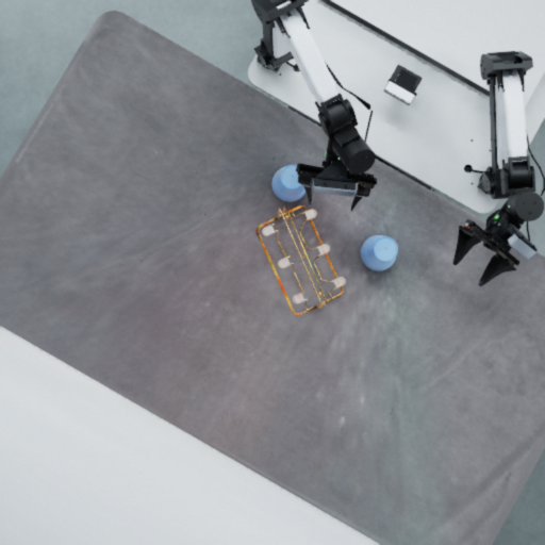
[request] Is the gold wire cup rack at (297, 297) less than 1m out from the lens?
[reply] no
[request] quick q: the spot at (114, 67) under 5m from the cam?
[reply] yes
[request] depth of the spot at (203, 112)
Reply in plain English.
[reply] Somewhere near 2.45m.
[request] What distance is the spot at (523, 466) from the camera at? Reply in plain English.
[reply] The spot at (523, 466) sits about 2.43m away.
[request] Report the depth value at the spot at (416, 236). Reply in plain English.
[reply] Approximately 2.45m.
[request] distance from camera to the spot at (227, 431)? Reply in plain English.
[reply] About 2.40m.
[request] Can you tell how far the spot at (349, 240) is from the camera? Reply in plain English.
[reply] I'd say 2.44m.
